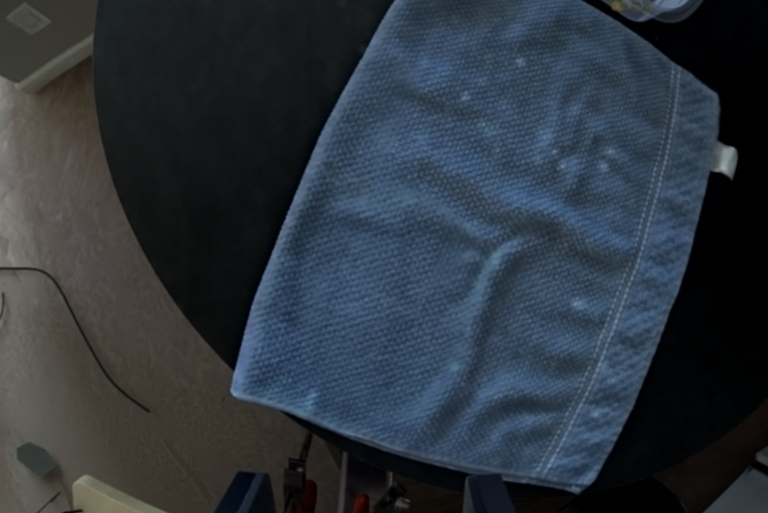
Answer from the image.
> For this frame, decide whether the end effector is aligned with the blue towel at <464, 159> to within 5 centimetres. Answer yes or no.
no
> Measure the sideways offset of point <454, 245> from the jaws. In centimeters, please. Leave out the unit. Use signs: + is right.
+5.1
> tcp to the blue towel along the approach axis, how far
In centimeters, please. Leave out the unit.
24.3
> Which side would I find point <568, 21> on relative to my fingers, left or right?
right
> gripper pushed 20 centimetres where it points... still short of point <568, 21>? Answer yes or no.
yes
